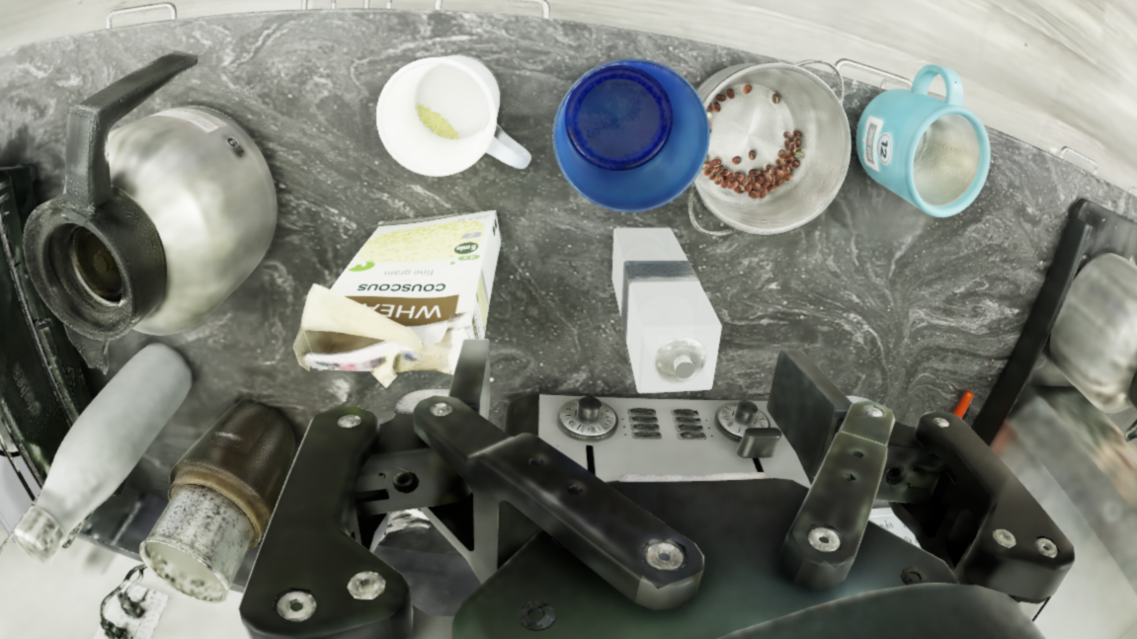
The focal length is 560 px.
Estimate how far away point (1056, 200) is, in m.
0.394
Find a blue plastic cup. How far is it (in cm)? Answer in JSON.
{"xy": [647, 140], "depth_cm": 33.8}
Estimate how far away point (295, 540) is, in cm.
7.3
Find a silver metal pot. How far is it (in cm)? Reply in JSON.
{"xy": [770, 121], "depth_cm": 38.4}
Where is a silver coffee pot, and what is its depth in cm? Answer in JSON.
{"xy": [211, 189], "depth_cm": 33.1}
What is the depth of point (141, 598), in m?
0.499
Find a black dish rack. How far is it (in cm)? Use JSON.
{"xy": [11, 335], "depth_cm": 38.8}
